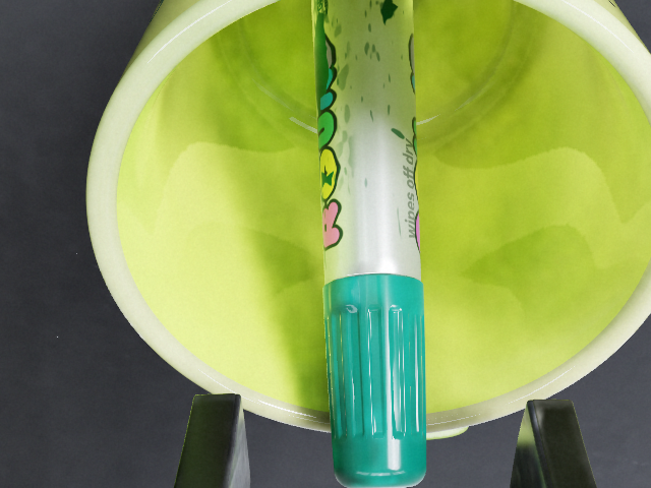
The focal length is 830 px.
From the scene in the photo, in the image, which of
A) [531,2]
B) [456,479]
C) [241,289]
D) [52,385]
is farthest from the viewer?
[456,479]

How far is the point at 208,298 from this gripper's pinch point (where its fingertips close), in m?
0.037

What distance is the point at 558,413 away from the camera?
122 millimetres

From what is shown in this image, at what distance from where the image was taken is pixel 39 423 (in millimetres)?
297

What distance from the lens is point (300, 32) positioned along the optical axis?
0.627 ft

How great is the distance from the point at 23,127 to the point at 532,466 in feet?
0.529

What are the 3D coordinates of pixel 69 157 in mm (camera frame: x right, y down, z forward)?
(-69, -23, 225)

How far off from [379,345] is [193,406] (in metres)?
0.030

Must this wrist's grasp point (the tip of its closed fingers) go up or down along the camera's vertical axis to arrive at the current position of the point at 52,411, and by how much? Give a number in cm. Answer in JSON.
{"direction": "down", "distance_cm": 2.8}

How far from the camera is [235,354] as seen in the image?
0.143 metres

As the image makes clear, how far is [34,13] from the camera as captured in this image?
20.0 centimetres

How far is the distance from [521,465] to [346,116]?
0.208ft

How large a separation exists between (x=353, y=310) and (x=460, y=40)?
0.284ft

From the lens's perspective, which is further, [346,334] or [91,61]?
[91,61]

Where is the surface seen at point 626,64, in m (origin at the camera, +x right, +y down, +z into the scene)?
(0.036, -0.022, 0.100)

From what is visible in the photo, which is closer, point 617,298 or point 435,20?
point 617,298

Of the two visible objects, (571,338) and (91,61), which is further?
(91,61)

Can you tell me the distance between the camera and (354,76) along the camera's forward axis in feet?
0.467

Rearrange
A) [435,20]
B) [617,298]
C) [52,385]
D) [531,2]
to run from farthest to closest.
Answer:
[52,385], [435,20], [617,298], [531,2]

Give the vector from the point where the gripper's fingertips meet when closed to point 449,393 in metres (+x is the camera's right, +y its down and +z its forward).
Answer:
(0.013, -0.004, 0.012)

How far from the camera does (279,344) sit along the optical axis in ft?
0.495

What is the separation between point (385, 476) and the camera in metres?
0.126

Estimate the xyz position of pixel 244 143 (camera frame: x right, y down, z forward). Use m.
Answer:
(-0.018, -0.022, 0.187)

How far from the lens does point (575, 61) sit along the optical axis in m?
0.158

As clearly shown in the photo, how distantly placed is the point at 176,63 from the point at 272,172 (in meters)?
0.087

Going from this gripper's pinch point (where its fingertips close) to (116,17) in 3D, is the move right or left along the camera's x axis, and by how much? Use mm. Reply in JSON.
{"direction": "left", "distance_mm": 58}

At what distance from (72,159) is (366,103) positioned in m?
0.113
